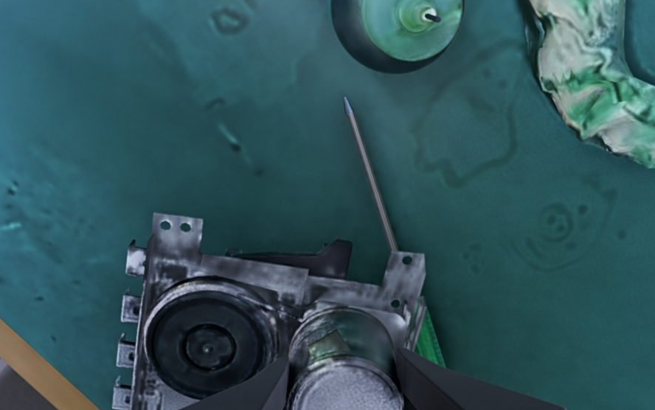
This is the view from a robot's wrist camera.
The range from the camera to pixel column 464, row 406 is 118 millimetres.
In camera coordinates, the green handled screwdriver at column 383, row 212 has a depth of 247 millimetres.
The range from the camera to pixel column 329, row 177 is 251 millimetres.
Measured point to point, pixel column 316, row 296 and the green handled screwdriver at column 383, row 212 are 54 millimetres apart.
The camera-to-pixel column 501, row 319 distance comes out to 270 millimetres.
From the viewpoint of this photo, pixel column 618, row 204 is 255 millimetres away.
